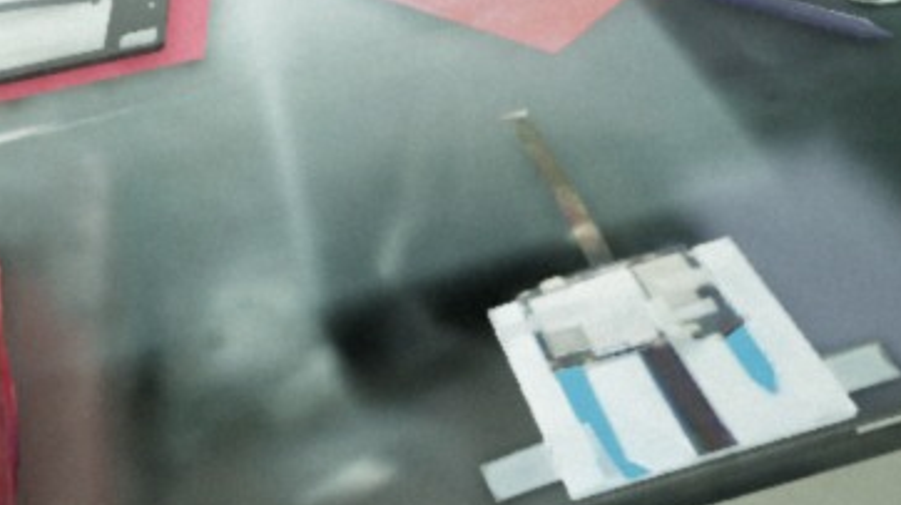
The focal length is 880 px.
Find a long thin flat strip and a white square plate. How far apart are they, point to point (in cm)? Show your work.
Long thin flat strip: pixel (586, 237), depth ~ 46.4 cm
White square plate: pixel (695, 339), depth ~ 40.9 cm
Offset across the image ~ 6.8 cm
Depth offset = 46.4 - 40.9 = 5.5 cm
Straight-line distance = sqrt(offset across the image**2 + depth offset**2) = sqrt(6.8**2 + 5.5**2) = 8.7 cm
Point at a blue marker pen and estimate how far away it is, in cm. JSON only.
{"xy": [780, 8], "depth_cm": 56.5}
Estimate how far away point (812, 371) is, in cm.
38.6
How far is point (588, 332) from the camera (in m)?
0.416
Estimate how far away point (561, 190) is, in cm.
49.0
